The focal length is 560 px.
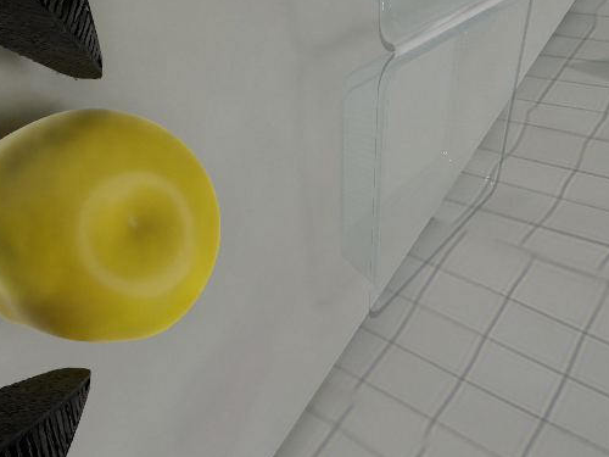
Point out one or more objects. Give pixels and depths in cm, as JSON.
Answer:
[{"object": "round yellow produce", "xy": [82, 251], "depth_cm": 15.0}]

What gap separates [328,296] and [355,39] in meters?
0.183

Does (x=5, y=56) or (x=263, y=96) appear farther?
(x=263, y=96)

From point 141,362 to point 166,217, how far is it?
0.143 meters

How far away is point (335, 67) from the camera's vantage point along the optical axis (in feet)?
1.115

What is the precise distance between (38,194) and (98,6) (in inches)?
3.83

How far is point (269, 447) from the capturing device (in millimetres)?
416

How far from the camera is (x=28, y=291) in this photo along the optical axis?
15.0 centimetres

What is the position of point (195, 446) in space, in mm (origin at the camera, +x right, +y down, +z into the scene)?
(-67, 133, 342)

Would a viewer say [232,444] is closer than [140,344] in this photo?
No

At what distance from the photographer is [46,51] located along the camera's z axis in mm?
158

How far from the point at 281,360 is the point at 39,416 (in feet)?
0.863

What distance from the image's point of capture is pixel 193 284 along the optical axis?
0.571 ft

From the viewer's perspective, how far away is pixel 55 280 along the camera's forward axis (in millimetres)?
148

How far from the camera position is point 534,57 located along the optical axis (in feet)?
2.079

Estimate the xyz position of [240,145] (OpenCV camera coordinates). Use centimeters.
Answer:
(-3.4, -4.4, 29.4)

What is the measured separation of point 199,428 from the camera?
339 mm

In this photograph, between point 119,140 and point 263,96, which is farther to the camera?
point 263,96
